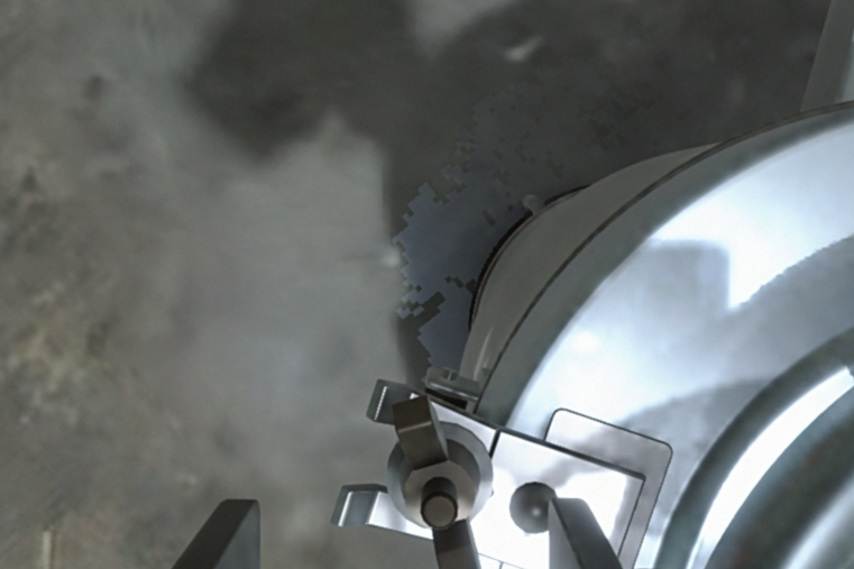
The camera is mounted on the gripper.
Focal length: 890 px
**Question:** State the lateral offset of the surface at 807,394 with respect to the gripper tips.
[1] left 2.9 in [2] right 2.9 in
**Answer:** 2

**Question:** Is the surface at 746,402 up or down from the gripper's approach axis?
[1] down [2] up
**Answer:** 2

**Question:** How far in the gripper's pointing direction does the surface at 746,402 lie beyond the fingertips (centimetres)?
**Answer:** 2.1 cm

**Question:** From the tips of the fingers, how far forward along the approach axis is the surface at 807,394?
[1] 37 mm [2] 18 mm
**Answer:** 2

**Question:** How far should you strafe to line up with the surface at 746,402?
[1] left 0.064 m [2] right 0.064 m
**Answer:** 2

